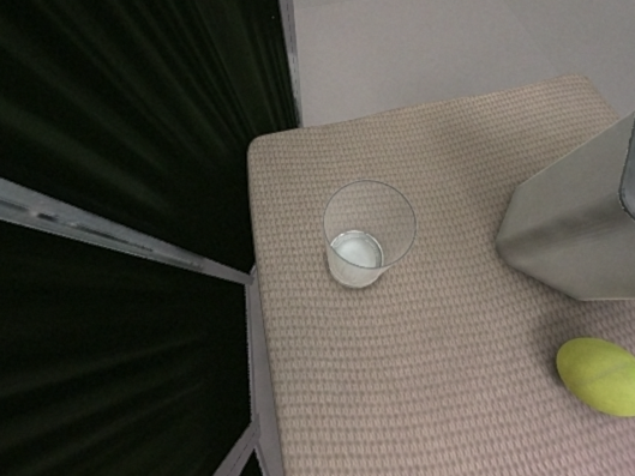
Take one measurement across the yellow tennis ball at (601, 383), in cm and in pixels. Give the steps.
True span ≈ 6.3 cm
Edges: (588, 403), (624, 350)
Span in pixels = √((624 − 588)² + (403 − 350)²) = 64 px
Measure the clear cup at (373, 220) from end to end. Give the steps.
True span ≈ 9.2 cm
Edges: (326, 258), (405, 196)
Span in pixels = √((405 − 326)² + (258 − 196)²) = 100 px
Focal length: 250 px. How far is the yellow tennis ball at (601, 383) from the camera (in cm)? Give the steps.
Distance from the camera = focal length × true span / span in pixels = 250 × 6.3 / 64 = 24.6 cm
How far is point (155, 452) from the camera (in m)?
0.383
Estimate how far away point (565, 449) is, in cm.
25.9
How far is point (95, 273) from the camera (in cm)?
33.4
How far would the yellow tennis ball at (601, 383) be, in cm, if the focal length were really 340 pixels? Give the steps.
Distance from the camera = focal length × true span / span in pixels = 340 × 6.3 / 64 = 33.5 cm
